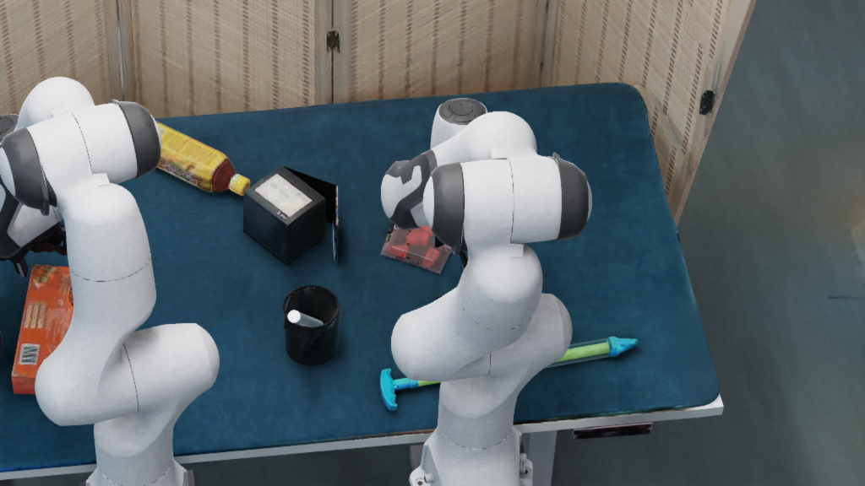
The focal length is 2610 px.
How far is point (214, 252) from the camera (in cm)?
422.3
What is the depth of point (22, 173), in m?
3.44
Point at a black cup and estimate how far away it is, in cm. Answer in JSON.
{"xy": [303, 341], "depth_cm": 403.0}
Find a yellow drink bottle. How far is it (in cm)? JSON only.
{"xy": [183, 153], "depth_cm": 428.5}
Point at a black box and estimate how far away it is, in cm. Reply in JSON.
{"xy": [283, 215], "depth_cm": 415.1}
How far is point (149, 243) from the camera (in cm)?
423.1
